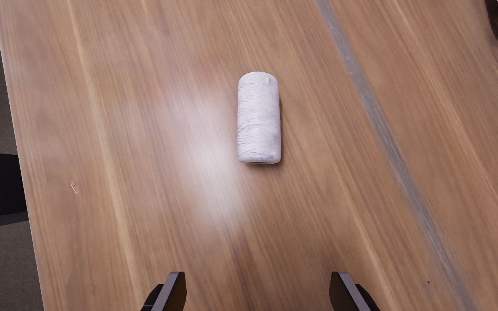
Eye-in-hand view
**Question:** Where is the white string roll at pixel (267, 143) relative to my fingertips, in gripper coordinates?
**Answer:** 14 mm to the right, 67 mm up, 84 mm forward.

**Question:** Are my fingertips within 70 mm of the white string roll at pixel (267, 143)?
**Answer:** No.

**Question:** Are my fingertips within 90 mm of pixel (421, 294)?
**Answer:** No.

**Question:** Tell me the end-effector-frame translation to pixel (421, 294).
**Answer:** 196 mm to the right, 109 mm down, 68 mm forward.

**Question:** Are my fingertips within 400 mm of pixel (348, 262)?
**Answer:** Yes.

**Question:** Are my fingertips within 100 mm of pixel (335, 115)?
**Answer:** No.

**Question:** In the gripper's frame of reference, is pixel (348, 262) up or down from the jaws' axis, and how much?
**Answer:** 77 mm down.

